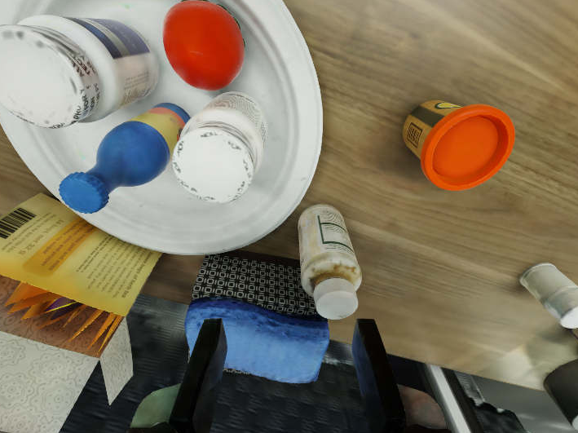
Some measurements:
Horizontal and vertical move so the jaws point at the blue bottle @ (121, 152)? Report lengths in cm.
Left: 8.1 cm, then up: 5.9 cm.
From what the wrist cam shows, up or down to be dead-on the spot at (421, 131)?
Up.
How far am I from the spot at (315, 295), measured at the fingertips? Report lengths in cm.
5.9 cm.
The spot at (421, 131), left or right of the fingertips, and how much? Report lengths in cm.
Right: 8.6 cm.
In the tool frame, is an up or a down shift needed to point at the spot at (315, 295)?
Down.
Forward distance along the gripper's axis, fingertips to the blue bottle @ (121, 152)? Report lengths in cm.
5.1 cm.
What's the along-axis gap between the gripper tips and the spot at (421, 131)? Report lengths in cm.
10.2 cm.
